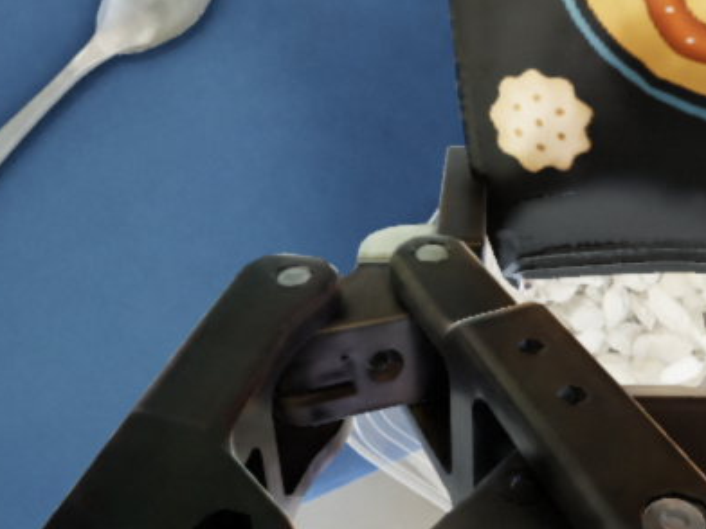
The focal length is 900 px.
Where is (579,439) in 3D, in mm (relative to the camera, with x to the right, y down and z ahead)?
(22, 16, 84)

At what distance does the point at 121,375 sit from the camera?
1.319 feet

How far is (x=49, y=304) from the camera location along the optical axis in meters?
0.396

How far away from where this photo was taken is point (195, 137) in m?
0.363

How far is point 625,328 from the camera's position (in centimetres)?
32.9

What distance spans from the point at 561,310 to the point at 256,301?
23.6 cm

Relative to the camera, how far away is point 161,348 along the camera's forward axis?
0.395 meters

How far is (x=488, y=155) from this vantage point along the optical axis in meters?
0.143

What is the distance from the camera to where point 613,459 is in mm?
81

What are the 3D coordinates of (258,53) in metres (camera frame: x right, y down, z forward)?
(-0.035, -0.082, 0.348)

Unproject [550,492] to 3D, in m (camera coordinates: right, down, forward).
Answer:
(0.019, 0.022, 0.085)

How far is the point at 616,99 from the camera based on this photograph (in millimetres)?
127

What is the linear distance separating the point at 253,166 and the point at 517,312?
271mm

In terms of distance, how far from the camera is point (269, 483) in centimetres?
11.0
